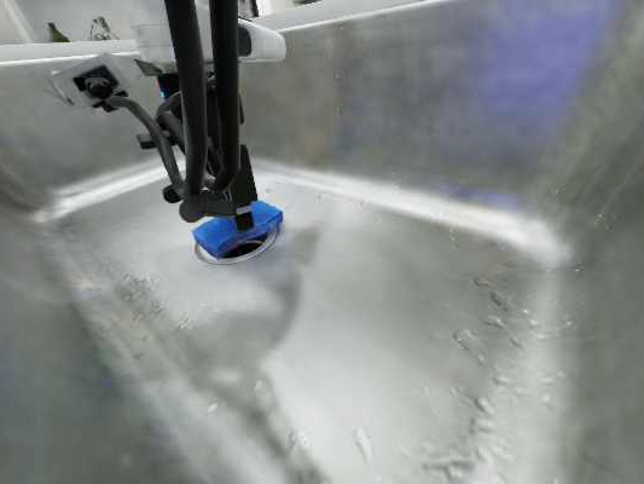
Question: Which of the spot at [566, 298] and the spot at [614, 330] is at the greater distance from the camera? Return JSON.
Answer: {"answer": "spot at [566, 298]"}

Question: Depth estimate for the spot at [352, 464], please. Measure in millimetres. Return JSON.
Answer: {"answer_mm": 141}

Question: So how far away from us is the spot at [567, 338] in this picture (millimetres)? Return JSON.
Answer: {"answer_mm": 167}

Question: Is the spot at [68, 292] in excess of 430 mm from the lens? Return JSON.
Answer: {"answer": false}

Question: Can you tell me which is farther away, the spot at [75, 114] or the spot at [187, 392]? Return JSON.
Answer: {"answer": "spot at [75, 114]"}

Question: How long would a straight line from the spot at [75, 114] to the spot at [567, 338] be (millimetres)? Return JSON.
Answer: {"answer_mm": 730}

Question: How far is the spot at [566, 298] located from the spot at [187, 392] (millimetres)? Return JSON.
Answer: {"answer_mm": 302}

